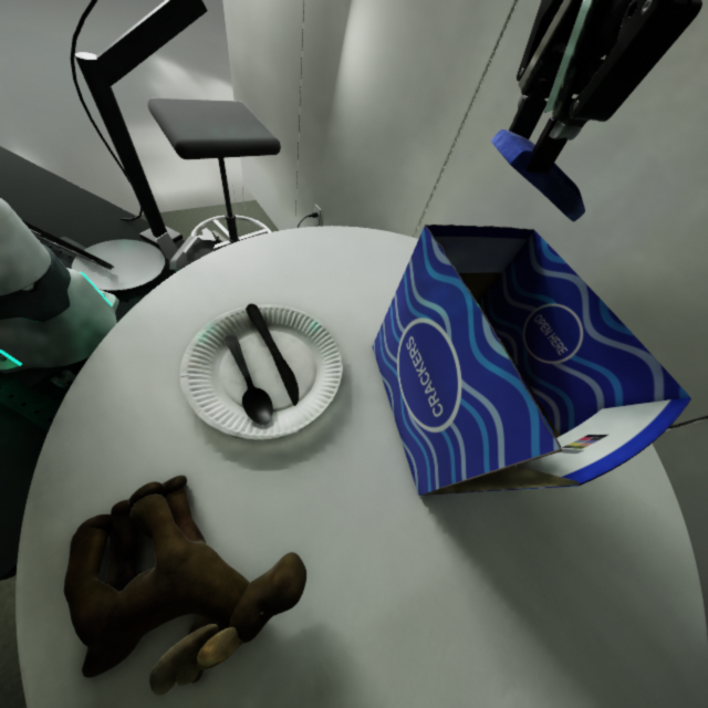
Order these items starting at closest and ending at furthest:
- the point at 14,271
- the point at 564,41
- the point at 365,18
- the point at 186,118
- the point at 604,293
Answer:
the point at 564,41
the point at 14,271
the point at 604,293
the point at 365,18
the point at 186,118

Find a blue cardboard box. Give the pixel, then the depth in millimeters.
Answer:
[490,350], 235 millimeters

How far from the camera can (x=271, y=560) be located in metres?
0.303

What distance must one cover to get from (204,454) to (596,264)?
0.958 meters

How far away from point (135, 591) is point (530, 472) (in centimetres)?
36.3

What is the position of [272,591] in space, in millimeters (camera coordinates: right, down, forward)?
(-69, 201, 237)

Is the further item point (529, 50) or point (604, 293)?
point (604, 293)

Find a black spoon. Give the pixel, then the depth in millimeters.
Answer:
(257,406), 387 millimeters

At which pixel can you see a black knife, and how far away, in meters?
(285, 371), 0.422 meters

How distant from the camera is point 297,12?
4.031ft

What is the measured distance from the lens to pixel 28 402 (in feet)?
1.435

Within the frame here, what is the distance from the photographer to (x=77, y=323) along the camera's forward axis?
42.7 cm

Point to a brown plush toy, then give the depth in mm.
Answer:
[152, 508], 266 mm

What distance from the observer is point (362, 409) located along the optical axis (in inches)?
16.52

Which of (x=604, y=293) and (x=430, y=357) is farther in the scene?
(x=604, y=293)

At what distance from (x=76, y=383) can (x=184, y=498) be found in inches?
8.55

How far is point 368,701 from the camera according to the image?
0.262 meters

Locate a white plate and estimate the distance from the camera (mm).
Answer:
[319, 354], 451 mm

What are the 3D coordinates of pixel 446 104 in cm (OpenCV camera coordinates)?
(28.7, -77.5, 86.8)

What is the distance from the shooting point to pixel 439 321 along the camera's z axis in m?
0.295

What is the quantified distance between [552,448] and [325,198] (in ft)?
5.601

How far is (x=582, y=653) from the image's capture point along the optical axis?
1.033 ft
